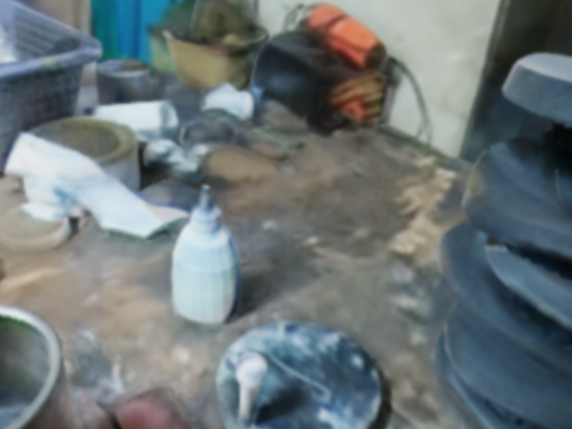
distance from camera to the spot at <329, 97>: 65 cm.
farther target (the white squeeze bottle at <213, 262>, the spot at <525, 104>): The white squeeze bottle at <213, 262>.
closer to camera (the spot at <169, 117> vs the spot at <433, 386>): The spot at <433, 386>.
